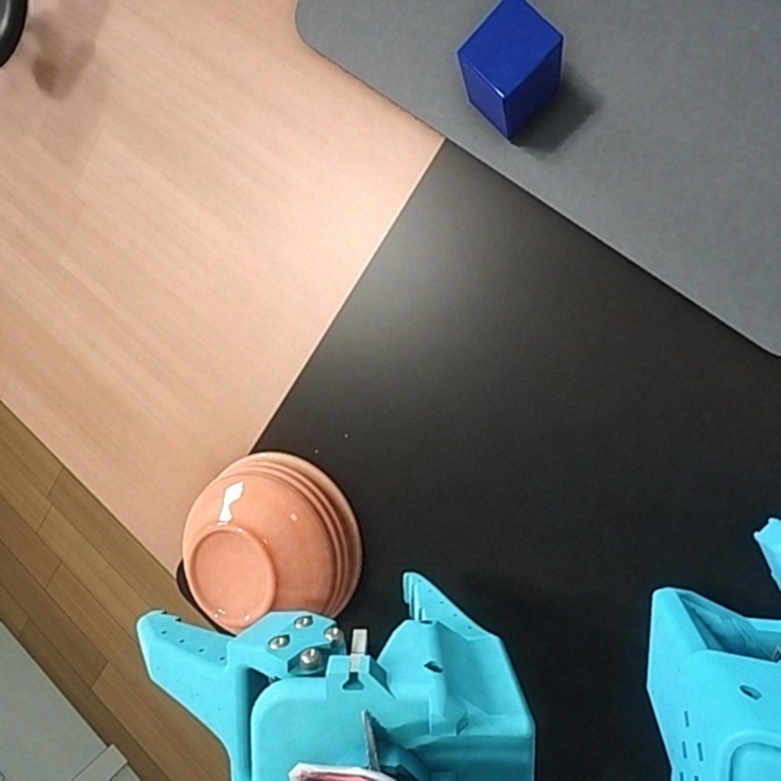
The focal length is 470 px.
In the gripper frame, how far must I translate up or down so I'm aligned with the point at (175, 492)?
Answer:
10 millimeters up
how far ahead of the gripper tips is the orange bowl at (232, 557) along its axis
Answer:
22 millimeters
The point at (547, 400) - up or down from the gripper's centerline in the wrist image?
Answer:
up
Check: the orange bowl lies to the left of the end effector? Yes or no?
Answer:
yes
need to line the fingers up with the point at (547, 400), which way, left or right?
Answer:
right
If the gripper were to line up with the point at (175, 492), would it shift left or right?
Answer:
left
How far must I push the gripper forward so the fingertips line up with the point at (209, 566)?
Answer:
26 millimeters
